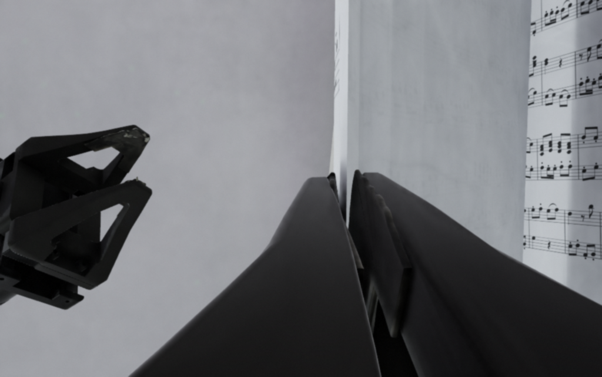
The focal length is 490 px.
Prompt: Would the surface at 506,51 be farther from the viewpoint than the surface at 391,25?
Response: Yes

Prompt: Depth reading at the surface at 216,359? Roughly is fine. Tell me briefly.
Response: That's 3 cm.

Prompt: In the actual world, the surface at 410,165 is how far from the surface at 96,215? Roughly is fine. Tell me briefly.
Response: They're about 29 cm apart.

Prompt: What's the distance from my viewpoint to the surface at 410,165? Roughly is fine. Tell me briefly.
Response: It's about 15 cm away.

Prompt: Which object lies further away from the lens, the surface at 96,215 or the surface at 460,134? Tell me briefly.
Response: the surface at 96,215

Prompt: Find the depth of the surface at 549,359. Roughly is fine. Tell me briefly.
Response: 3 cm or so.

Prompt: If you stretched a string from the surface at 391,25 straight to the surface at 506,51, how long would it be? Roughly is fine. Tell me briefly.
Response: About 11 cm apart.

